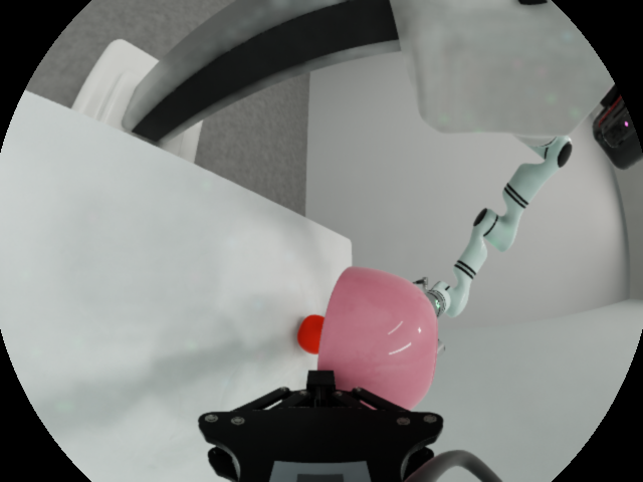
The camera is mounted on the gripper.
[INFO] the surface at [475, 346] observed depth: 1.064 m
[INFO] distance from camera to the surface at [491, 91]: 0.150 m
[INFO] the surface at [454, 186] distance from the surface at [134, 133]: 2.066 m
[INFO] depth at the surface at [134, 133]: 0.429 m
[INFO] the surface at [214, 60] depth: 0.280 m
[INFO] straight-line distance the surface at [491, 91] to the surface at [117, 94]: 0.787 m
